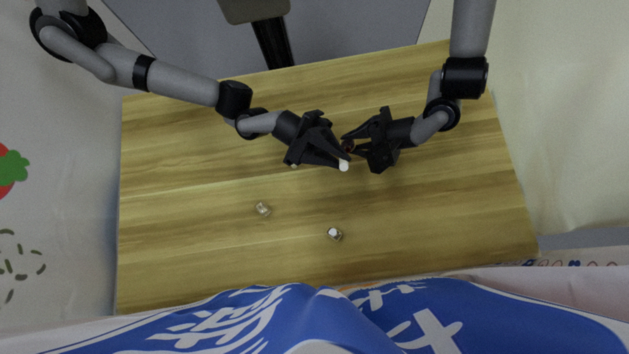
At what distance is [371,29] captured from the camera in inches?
68.80

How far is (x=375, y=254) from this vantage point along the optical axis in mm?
733

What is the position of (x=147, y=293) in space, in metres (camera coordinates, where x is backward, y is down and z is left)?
(-0.757, 0.284, 0.408)

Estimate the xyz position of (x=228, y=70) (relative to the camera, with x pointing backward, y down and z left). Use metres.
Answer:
(-1.763, -0.606, 0.491)

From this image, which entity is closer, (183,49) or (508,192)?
(508,192)

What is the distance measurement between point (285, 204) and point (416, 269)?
1.136ft

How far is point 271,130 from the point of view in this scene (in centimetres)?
55.4

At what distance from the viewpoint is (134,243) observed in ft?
2.597

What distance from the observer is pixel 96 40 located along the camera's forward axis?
525 mm

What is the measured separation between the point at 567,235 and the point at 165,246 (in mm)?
1631

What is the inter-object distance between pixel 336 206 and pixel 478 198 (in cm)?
33.9

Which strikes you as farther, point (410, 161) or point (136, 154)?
point (136, 154)

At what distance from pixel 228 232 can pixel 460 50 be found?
2.055 ft

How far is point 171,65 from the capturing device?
22.09 inches

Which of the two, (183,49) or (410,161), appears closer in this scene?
(410,161)

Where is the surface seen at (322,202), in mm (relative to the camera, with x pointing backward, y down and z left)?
(-775, 64, -19)

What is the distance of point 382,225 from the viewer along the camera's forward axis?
0.748 metres

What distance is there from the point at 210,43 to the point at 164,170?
126.2 centimetres

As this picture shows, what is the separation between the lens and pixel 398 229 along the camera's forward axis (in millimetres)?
743

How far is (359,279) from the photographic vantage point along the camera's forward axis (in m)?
0.722

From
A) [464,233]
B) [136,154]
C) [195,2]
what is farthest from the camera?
[195,2]

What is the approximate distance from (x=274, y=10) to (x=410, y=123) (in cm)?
46.4

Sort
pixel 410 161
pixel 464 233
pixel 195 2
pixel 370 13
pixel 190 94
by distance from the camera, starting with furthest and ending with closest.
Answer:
pixel 195 2
pixel 370 13
pixel 410 161
pixel 464 233
pixel 190 94
